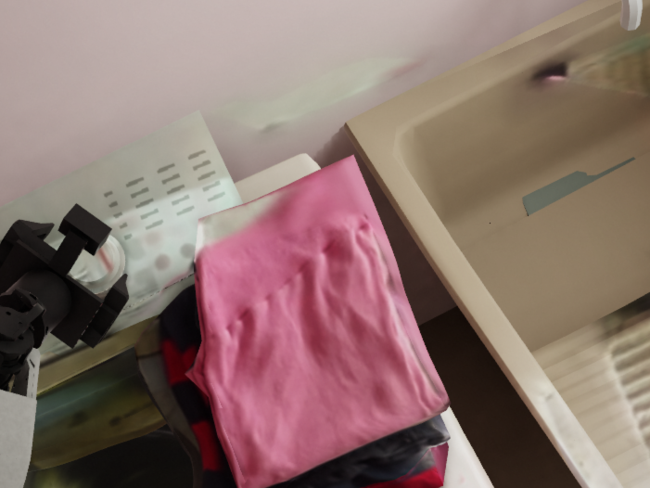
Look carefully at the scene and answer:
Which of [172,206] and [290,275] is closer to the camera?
[290,275]

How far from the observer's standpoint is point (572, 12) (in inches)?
79.31

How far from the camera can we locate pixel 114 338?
1739 millimetres

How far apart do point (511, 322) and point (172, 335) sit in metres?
0.59

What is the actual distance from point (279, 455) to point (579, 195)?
780 mm

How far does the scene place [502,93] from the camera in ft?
6.61

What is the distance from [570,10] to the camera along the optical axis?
201.6 cm

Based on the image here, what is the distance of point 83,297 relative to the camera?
1.61 m

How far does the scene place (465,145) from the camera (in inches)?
81.52

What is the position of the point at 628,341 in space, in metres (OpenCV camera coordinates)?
(0.361, 0.117, 1.981)

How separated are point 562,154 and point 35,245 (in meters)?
0.84

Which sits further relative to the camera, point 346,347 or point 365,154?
point 365,154

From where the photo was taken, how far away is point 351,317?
161.3 cm

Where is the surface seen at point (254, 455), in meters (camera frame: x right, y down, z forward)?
(-0.067, 0.202, 1.594)

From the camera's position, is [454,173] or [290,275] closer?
[290,275]

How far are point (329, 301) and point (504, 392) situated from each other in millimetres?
1101

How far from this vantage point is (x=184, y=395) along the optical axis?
5.546 feet
